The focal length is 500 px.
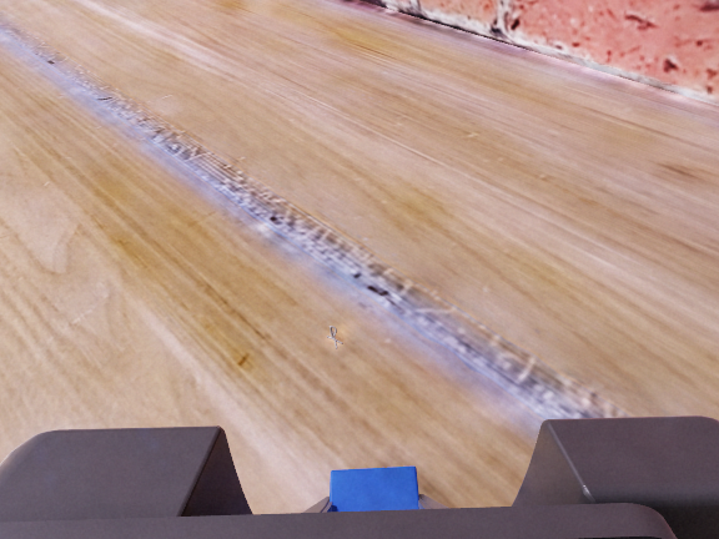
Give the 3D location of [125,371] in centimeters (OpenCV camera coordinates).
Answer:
(-9.9, 4.3, 22.0)

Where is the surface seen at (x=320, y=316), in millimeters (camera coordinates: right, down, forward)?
(-18, 21, 231)

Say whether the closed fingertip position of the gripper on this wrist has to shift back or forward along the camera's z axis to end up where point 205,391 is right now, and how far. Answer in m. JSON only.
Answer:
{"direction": "forward", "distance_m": 0.057}

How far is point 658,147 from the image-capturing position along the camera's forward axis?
0.985 feet

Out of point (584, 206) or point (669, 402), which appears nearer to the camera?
point (669, 402)

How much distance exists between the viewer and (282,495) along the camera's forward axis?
0.176m

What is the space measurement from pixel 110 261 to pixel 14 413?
8.7 centimetres

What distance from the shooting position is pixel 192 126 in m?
0.366

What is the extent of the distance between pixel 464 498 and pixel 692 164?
0.796ft

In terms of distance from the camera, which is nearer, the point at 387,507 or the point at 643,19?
the point at 387,507

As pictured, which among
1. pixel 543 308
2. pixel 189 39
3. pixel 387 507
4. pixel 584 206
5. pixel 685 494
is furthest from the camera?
pixel 189 39

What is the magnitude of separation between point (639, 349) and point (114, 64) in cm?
47.1

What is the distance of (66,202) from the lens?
1.025 ft

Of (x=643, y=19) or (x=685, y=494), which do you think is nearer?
(x=685, y=494)

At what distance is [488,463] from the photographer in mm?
176

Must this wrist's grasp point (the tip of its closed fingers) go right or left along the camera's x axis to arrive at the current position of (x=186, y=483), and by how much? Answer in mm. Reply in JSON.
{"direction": "left", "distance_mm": 19}

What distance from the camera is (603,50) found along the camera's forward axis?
36.2cm

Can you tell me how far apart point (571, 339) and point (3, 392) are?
0.785 feet

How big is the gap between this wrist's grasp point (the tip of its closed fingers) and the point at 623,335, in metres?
0.130

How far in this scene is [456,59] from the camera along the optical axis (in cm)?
41.1

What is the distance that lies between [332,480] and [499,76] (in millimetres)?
338

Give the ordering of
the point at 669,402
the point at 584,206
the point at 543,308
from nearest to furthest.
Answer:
the point at 669,402 < the point at 543,308 < the point at 584,206

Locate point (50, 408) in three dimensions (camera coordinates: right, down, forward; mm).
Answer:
(-124, 56, 210)

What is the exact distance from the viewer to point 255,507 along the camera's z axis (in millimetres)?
174

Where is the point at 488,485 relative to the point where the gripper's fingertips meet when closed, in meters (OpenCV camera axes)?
(0.041, 0.002, 0.019)

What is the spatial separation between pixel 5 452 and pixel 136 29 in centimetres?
45.3

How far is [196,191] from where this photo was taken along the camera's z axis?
309mm
